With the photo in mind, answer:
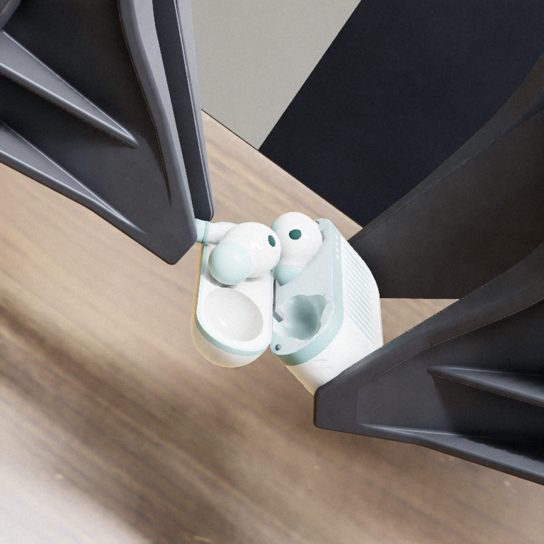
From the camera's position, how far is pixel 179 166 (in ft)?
1.207

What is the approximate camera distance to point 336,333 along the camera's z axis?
360mm

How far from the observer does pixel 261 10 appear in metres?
1.748

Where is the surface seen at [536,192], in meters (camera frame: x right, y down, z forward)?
(0.076, -0.023, 0.401)

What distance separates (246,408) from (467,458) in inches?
5.42

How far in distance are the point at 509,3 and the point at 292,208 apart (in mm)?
258

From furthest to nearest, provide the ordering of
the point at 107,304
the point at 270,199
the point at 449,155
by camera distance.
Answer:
1. the point at 449,155
2. the point at 270,199
3. the point at 107,304

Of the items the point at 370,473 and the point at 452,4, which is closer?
the point at 370,473

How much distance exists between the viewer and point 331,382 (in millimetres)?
362

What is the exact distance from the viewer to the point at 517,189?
0.401 m

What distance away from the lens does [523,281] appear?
32.9 centimetres

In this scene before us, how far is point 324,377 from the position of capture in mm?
363

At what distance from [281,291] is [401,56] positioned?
42.8cm

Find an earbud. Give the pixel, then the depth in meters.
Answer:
[248,252], 0.377 meters

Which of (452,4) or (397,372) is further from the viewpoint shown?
(452,4)

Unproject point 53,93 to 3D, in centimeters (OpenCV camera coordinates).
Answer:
(-5.6, -4.5, 35.6)

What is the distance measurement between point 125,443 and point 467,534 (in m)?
0.127

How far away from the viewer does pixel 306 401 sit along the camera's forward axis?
0.494 m
